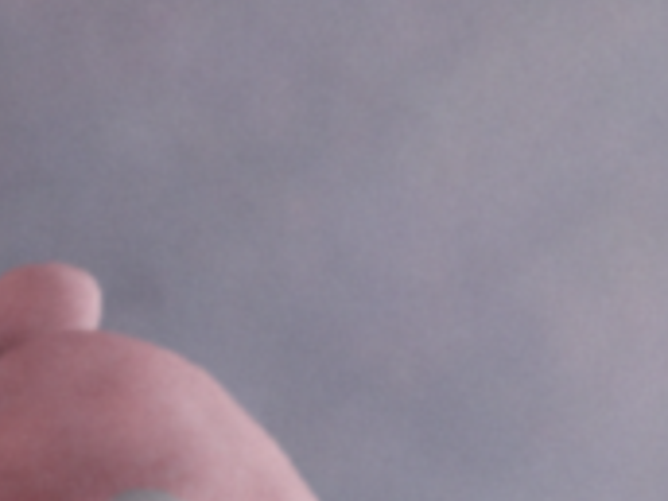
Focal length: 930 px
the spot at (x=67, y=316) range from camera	7.5 in
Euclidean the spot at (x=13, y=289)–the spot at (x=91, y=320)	0.7 in
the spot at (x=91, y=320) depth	7.7 in
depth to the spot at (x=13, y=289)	7.5 in
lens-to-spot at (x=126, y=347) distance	6.4 in
